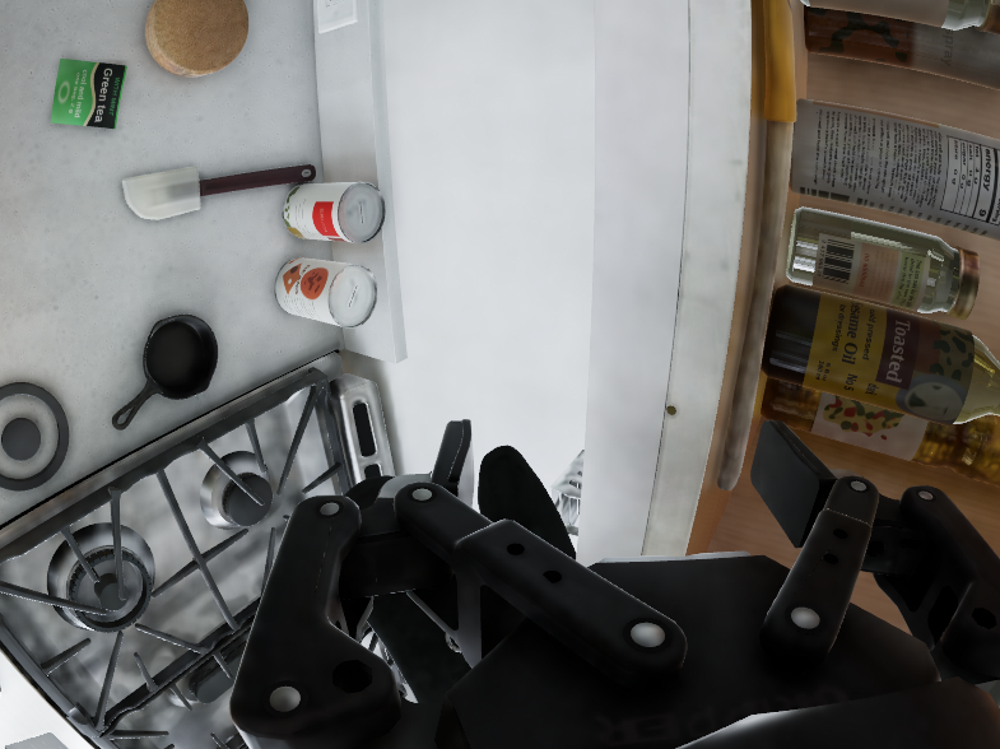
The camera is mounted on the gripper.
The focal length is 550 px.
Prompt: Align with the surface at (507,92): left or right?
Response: left

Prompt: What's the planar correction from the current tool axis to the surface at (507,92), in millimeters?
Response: Move the gripper 39 mm left and 167 mm up.

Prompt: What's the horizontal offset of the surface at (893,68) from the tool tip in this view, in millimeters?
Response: That's 251 mm right.

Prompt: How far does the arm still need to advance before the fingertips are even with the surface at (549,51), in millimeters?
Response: 377 mm along the approach axis.

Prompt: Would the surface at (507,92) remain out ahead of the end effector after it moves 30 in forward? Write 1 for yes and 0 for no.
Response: 0

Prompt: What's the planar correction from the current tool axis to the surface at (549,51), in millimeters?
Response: Move 1 mm right and 204 mm up.

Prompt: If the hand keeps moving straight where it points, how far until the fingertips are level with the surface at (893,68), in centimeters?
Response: Approximately 20.4 cm.

